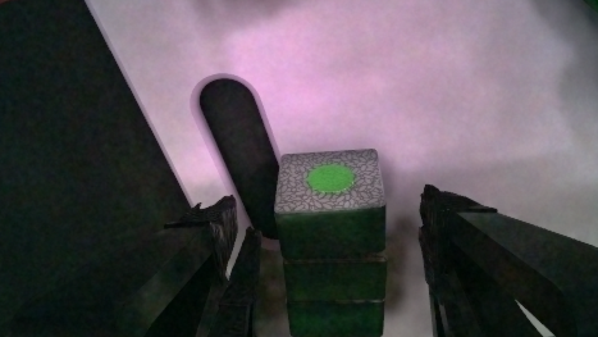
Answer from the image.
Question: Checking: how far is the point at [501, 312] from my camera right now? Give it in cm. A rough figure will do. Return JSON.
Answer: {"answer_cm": 11}

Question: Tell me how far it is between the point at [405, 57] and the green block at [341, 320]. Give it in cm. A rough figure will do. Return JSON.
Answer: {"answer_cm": 10}

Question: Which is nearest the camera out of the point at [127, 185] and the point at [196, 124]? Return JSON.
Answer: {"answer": "point at [196, 124]"}

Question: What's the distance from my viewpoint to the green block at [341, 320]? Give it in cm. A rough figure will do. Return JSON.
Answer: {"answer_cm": 17}

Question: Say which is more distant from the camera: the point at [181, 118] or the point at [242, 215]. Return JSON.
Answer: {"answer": "point at [242, 215]"}

